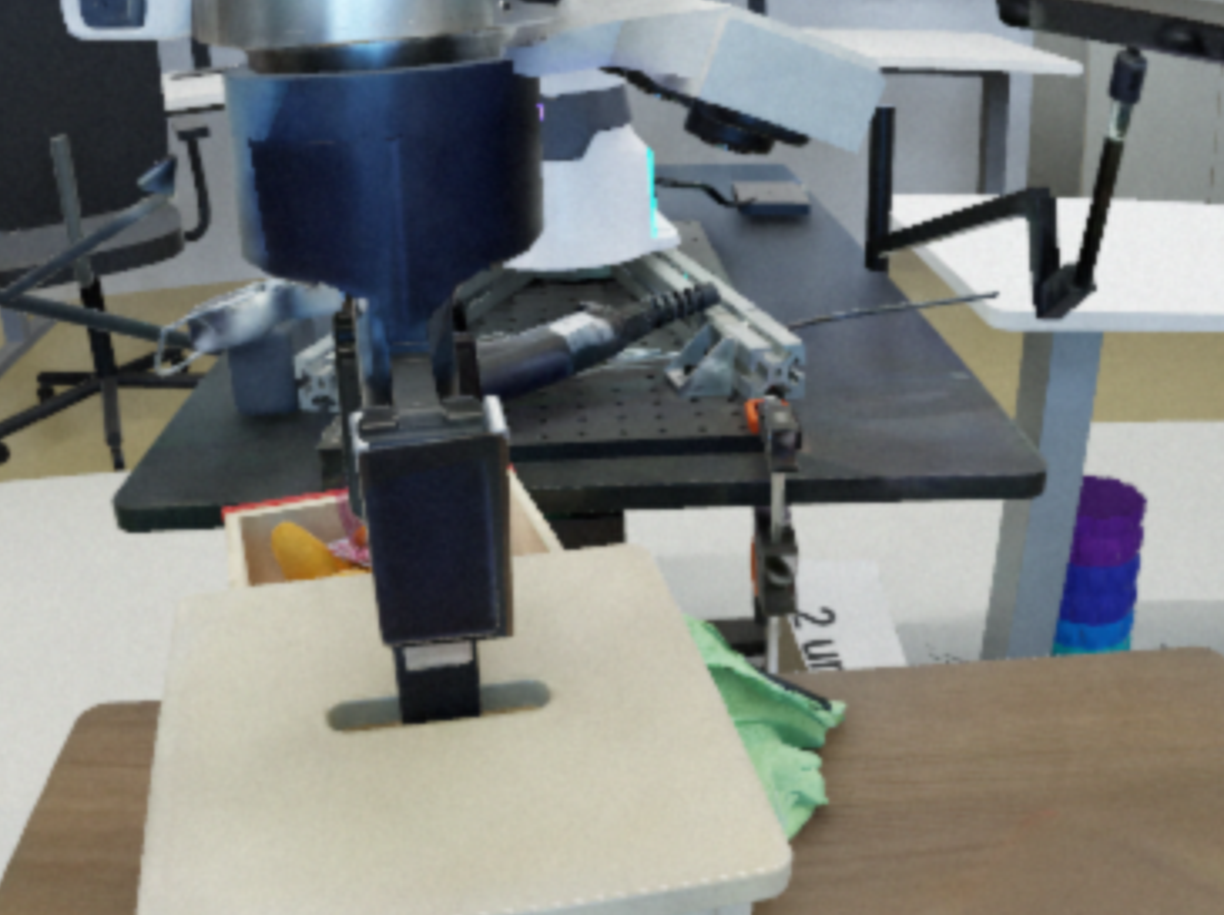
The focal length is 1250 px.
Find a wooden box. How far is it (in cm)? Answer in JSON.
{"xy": [300, 903], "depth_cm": 26.4}
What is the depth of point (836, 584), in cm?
171.0
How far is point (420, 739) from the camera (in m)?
0.312
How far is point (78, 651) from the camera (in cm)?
200.8
